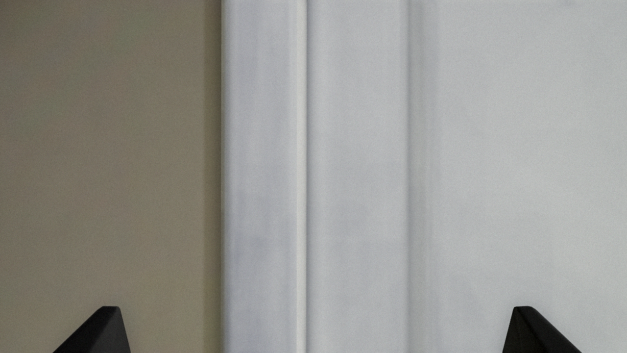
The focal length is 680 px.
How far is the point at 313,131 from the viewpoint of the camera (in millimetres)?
154

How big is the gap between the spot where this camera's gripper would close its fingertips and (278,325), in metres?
0.027

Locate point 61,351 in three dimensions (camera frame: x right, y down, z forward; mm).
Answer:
(-36, 25, 98)

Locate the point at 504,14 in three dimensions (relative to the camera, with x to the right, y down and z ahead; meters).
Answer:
(0.044, -0.037, 0.157)

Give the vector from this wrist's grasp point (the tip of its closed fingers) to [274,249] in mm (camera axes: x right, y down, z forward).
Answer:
(-9, -11, 25)

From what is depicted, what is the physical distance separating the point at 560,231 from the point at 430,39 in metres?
0.054

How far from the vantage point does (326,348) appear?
153 mm

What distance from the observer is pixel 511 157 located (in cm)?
15.7

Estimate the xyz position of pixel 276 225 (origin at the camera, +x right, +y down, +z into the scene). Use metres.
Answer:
(-0.008, 0.010, 0.143)

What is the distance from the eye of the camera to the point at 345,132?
0.155 metres

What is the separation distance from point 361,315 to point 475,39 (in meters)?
0.068

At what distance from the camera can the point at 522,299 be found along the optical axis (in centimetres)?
15.7

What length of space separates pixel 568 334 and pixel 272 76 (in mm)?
91

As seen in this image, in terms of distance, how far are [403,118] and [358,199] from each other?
0.021m

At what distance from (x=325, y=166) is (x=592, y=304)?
0.071 m

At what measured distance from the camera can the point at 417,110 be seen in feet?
0.510

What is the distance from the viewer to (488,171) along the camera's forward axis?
156 millimetres

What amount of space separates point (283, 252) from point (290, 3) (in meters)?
0.053

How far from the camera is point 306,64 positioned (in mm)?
153

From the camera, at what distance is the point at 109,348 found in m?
0.109

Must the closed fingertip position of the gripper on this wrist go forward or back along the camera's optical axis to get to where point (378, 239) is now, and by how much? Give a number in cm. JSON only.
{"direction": "forward", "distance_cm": 3.7}
